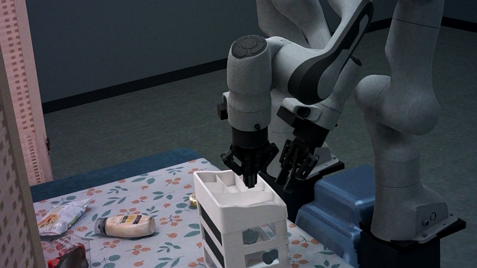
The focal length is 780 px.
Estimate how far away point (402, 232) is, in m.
1.90
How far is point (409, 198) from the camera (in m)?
1.89
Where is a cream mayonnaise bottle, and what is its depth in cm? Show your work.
Location: (118, 223)
Endpoints: (104, 225), (155, 225)
Size in pixels = 155 - 104 = 51 px
Actual size ~ 13.4 cm
Depth = focal length * actual size / size in pixels = 780 * 13.4 / 51 = 204.9 cm
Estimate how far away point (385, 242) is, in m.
1.94
